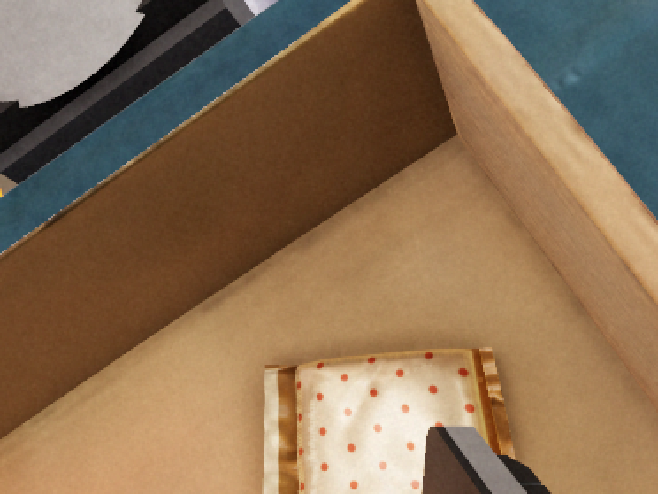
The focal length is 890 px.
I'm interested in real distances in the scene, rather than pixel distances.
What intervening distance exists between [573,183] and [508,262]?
0.103 m

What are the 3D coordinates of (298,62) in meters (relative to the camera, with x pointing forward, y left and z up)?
(0.278, 0.010, 0.057)

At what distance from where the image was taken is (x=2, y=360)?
331mm

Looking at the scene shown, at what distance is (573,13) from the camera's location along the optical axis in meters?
0.358

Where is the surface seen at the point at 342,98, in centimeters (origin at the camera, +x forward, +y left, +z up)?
(30.2, -0.4, 5.0)

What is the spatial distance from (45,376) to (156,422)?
50 millimetres

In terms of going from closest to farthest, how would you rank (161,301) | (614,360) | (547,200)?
(547,200) → (614,360) → (161,301)

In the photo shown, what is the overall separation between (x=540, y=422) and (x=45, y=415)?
206 mm

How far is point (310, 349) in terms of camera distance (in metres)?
0.344

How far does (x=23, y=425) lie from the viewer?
37.5 cm

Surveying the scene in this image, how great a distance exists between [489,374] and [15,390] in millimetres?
189

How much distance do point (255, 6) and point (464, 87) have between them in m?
0.626

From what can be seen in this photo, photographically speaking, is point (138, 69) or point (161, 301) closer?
point (161, 301)

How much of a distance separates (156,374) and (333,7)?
0.177 meters

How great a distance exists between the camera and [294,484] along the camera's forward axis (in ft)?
1.045

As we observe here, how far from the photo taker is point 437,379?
29.9 cm

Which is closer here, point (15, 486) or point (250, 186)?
point (250, 186)

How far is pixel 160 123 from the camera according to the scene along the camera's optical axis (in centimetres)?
40.9

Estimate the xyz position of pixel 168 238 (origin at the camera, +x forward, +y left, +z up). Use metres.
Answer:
(0.320, 0.058, 0.003)

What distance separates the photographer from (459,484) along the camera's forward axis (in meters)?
0.134

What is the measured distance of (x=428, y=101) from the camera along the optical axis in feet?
1.073

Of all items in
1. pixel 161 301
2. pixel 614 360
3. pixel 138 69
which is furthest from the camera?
pixel 138 69

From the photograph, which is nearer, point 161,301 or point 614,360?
point 614,360
